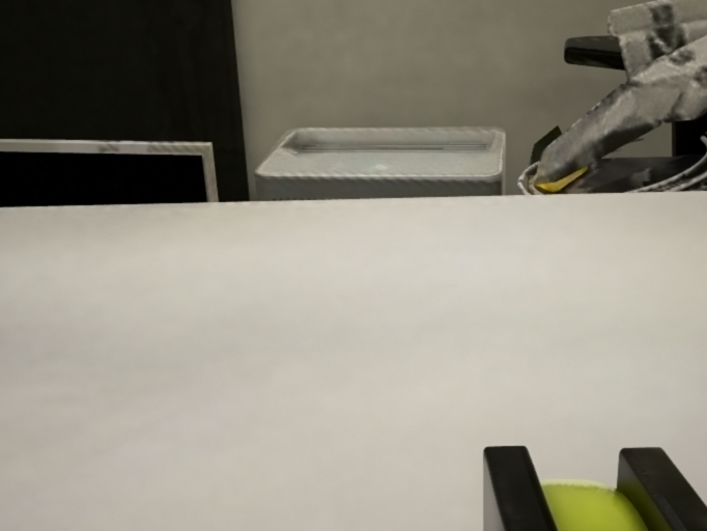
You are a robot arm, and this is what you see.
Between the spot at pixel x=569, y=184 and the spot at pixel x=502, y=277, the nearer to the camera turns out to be the spot at pixel x=502, y=277.
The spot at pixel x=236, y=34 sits 171.9 centimeters from the camera.
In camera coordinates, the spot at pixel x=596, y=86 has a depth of 170.2 centimeters.
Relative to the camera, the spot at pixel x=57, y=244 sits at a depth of 61.9 centimeters.
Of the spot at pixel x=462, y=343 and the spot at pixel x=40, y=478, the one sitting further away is the spot at pixel x=462, y=343.
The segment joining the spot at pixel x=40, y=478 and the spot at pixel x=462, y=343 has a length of 19.2 centimeters.
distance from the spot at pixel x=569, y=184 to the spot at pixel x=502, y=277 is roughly 78.2 centimeters
